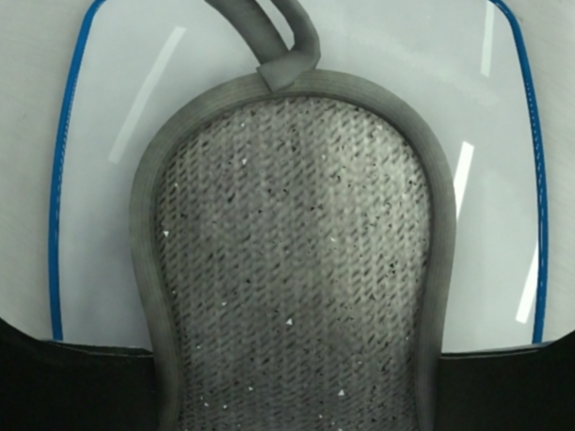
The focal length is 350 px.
<question>depth of the spot at (453,394)</question>
<answer>7 centimeters.</answer>
<question>How far is it from the spot at (356,141) over to the grey dish sponge at (275,337)?</question>
<answer>6 centimeters.</answer>
<question>How far does the camera sit from the grey dish sponge at (275,337)?</question>
<answer>9 centimeters.</answer>
<question>Depth reading at the spot at (504,423)?</question>
<answer>5 centimeters.</answer>
<question>Is the spot at (504,187) or the spot at (218,190) the nearer one?</question>
<answer>The spot at (218,190).</answer>
